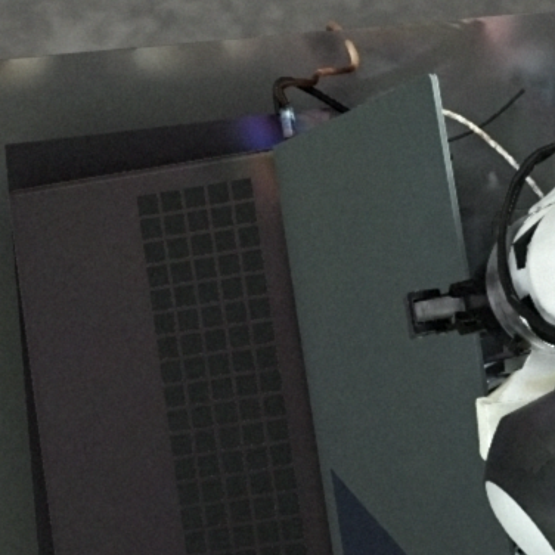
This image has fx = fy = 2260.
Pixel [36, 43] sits 2.89 m from the camera.
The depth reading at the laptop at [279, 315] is 1.76 m.
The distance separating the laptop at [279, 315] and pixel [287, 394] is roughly 0.06 m.
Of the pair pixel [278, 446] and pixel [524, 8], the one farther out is pixel [524, 8].
